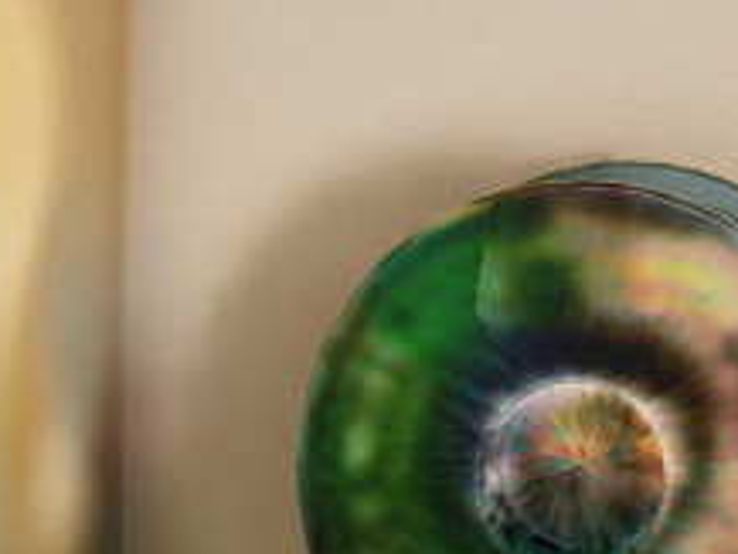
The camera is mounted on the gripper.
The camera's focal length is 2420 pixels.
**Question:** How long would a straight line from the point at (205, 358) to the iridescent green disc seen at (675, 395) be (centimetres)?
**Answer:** 6.0

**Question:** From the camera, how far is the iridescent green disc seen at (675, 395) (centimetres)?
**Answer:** 20.4

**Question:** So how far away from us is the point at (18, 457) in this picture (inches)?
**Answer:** 8.8

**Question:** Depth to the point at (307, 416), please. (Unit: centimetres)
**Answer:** 21.5

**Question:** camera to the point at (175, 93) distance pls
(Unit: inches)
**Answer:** 9.8

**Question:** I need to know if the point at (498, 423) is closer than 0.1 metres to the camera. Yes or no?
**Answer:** No

